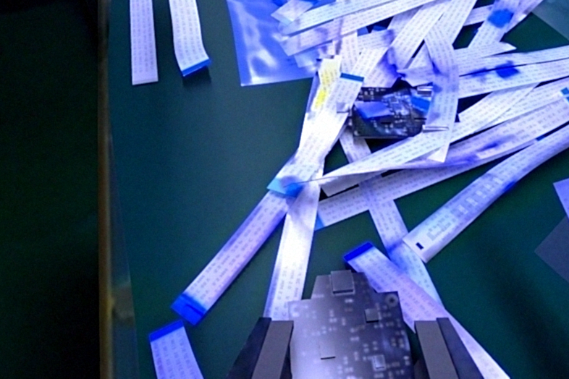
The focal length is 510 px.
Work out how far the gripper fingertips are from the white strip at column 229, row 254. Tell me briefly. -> My estimate: 8.7 centimeters.
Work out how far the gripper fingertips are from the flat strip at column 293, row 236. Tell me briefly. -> My estimate: 8.0 centimeters.
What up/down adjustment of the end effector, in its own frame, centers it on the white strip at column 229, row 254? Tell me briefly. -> It's 1.0 centimeters up in the gripper's frame.
